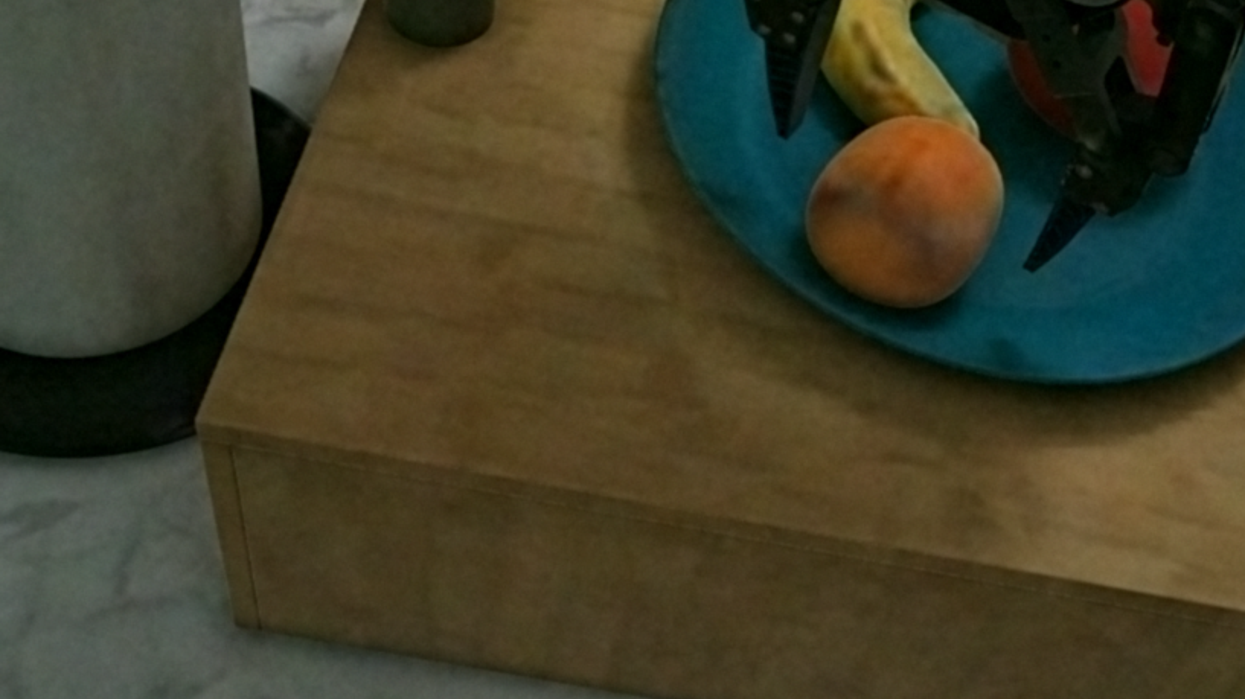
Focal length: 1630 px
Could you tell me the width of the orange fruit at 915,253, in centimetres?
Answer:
6.9 cm
